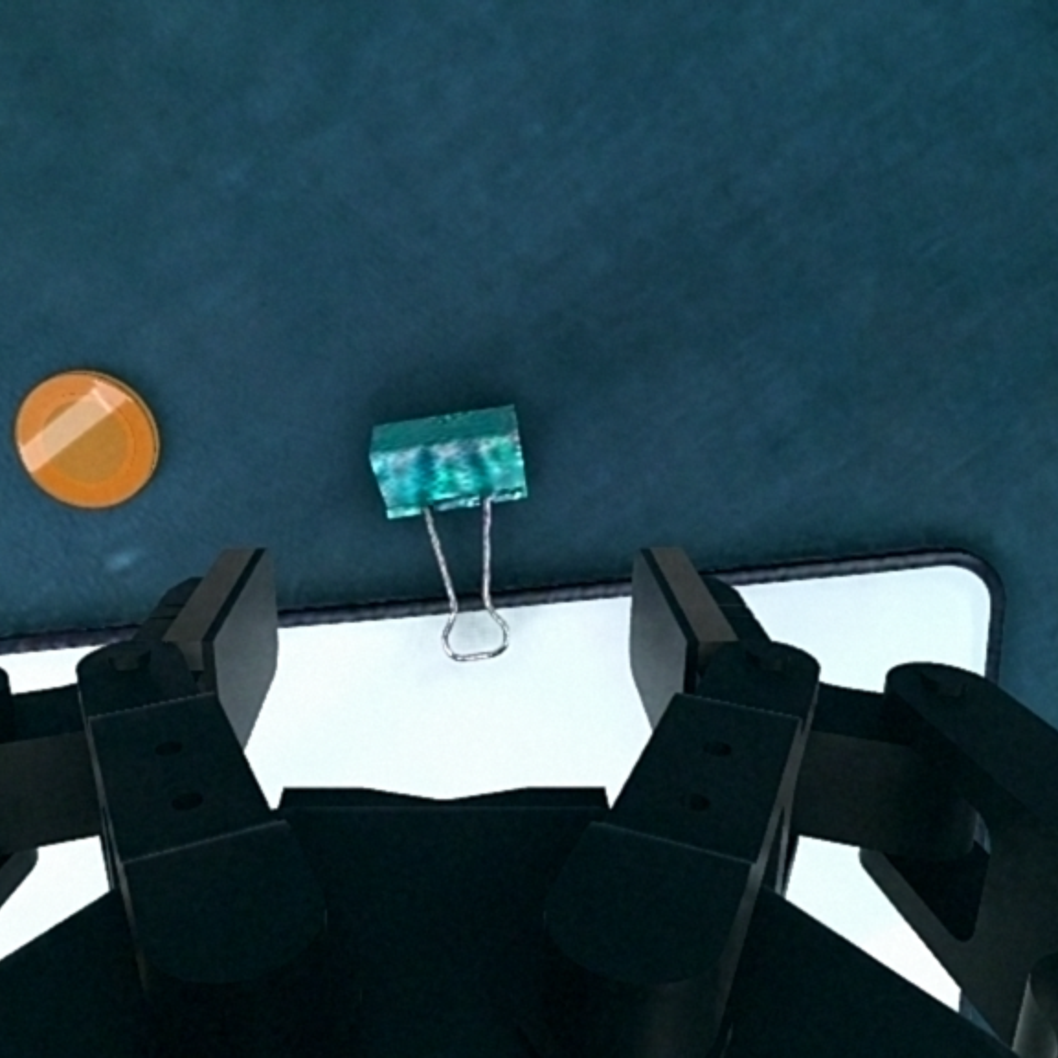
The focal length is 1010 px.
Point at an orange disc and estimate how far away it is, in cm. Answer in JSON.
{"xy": [68, 441], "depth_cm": 22.0}
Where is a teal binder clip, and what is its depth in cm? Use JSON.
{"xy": [416, 474], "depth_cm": 21.9}
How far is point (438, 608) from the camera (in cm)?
23.6
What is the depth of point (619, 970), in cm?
6.2
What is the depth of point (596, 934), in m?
0.07
